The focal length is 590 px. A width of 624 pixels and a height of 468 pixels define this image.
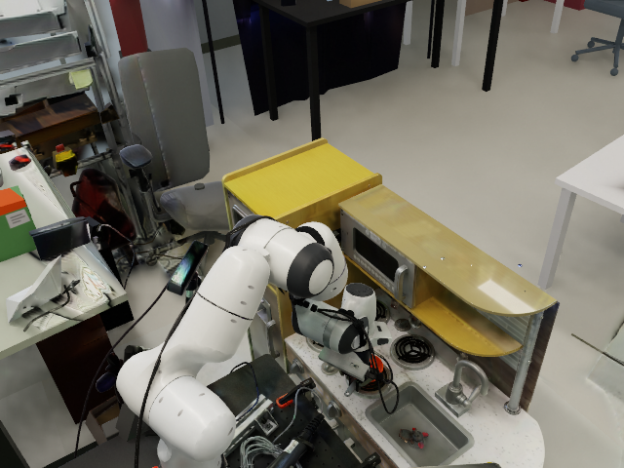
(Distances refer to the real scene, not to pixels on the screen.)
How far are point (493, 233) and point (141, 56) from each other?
1.951 meters

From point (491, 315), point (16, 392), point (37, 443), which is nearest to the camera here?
point (491, 315)

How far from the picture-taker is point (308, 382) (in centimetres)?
148.8

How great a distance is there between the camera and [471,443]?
1536mm

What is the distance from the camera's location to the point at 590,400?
2.284 meters

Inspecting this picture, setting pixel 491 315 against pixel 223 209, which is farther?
pixel 223 209

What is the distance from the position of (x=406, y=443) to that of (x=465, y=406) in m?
0.196

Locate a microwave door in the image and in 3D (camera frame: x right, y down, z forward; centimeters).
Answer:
(384, 264), at (20.1, 8.5, 163.3)

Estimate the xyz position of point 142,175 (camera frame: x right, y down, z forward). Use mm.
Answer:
(-755, -259, 2639)

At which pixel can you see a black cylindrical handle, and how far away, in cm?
[290, 460], 131.9 cm

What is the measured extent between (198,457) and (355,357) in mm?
614

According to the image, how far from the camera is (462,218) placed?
3234 mm

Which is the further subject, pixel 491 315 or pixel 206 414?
pixel 491 315

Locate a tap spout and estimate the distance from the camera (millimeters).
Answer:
(466,363), 1508 millimeters

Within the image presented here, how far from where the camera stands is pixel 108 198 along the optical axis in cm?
297.3

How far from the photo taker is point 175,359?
101.5cm

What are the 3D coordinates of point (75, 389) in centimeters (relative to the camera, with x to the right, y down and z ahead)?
(-88.6, 58.3, 221.7)

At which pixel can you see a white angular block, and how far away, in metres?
[47,285], 1.703 metres

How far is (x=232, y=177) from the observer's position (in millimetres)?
1773

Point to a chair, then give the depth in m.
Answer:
(175,90), 2.745 m

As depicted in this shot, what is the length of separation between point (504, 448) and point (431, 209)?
6.340ft

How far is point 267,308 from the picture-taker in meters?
1.868
